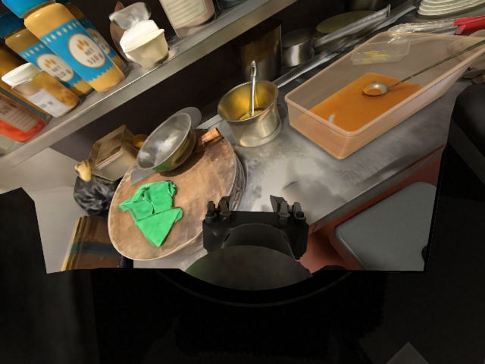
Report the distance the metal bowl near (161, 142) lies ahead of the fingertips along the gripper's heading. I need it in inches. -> 10.1 inches
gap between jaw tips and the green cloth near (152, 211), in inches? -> 11.4 inches
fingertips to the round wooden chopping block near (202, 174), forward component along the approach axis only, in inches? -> 6.2 inches
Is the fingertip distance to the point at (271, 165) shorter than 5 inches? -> No
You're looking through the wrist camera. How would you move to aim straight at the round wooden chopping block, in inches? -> Left by 5.2 inches, up by 0.6 inches
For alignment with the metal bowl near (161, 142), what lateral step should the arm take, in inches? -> Left by 11.8 inches
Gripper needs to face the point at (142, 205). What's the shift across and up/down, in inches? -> Left by 11.8 inches, down by 2.8 inches
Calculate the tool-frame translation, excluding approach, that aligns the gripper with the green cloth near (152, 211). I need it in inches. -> Left by 10.1 inches, down by 3.1 inches
